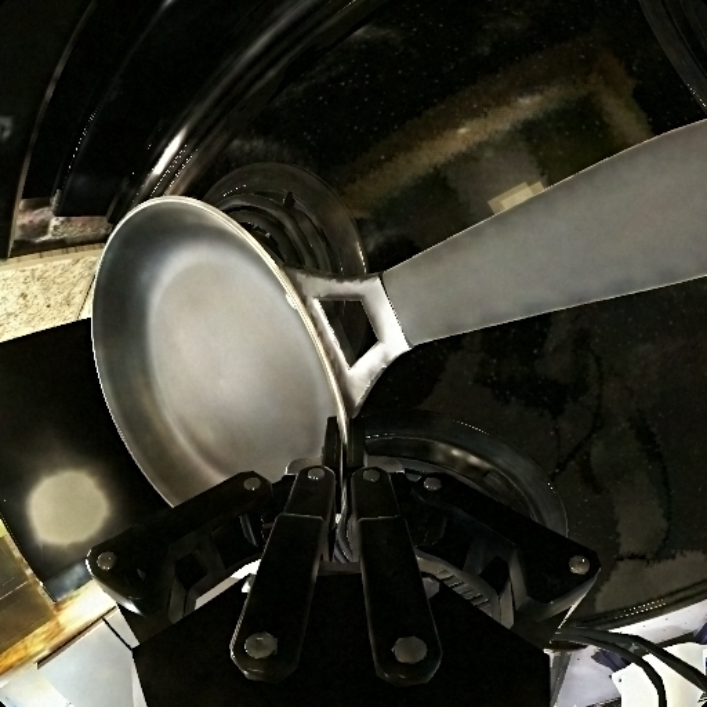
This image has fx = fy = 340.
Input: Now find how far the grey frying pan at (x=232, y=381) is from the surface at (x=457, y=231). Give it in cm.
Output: 15.5cm.
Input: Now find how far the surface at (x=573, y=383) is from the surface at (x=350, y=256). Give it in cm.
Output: 15.2cm.
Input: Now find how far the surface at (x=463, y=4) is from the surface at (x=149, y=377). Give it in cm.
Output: 33.9cm.
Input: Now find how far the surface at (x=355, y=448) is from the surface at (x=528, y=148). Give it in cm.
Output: 17.1cm.
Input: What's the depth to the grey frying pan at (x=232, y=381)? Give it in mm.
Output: 192mm.
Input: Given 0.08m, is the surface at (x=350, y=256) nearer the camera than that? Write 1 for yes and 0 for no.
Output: 0
